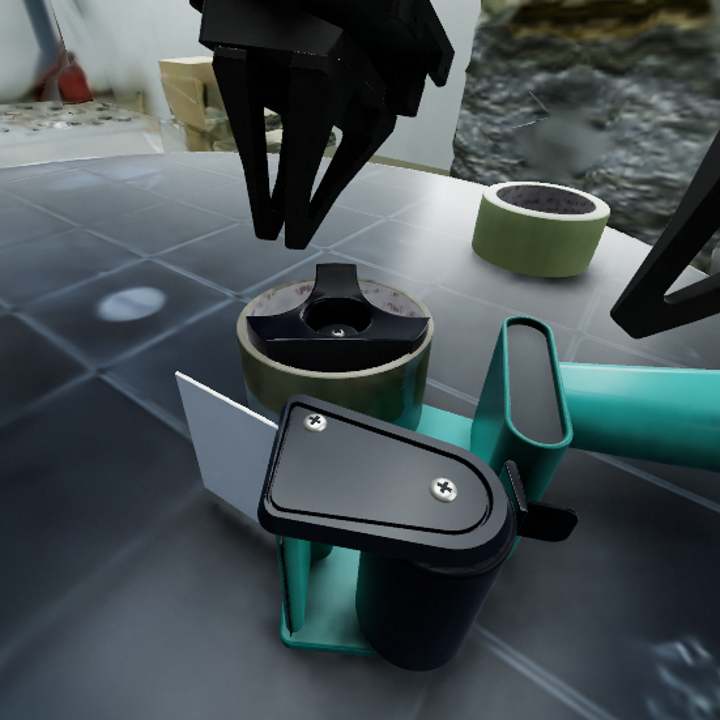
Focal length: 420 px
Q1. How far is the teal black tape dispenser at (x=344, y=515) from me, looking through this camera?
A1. 9.6 cm

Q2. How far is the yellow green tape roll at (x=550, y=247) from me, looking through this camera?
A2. 32.4 cm

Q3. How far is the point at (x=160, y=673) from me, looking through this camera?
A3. 12.6 cm

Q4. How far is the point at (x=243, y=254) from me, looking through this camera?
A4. 34.9 cm

